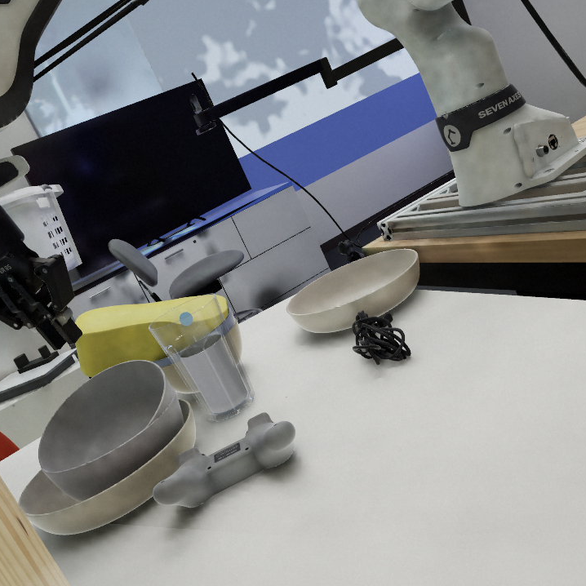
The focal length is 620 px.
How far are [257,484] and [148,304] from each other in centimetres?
42.1

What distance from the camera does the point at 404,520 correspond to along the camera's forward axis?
18.38 inches

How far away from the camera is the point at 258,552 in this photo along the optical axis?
0.51 metres

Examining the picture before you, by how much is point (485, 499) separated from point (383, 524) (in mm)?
79

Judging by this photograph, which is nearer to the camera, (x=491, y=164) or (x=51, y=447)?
(x=51, y=447)

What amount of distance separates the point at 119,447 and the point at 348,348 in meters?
0.33

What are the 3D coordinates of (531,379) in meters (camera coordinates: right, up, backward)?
(0.219, -0.079, -0.571)

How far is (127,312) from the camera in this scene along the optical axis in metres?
0.91

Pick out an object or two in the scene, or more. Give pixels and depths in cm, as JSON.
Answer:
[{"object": "large beige dish", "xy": [387, 286], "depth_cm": 86.4}, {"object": "grey game controller", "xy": [263, 435], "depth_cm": 59.8}, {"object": "white flat panel", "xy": [40, 375], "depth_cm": 182.0}, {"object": "cup", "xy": [210, 360], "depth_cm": 76.8}]

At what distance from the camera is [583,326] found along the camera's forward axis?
2.032 ft

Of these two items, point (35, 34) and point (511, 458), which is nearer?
point (511, 458)

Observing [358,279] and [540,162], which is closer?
[540,162]

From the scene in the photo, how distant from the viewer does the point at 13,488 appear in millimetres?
904

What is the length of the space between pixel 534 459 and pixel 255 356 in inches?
22.40

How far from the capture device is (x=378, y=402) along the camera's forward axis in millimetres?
659

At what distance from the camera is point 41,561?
39.4 centimetres

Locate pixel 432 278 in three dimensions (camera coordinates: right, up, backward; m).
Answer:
(0.244, 0.025, -1.090)

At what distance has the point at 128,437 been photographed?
780mm
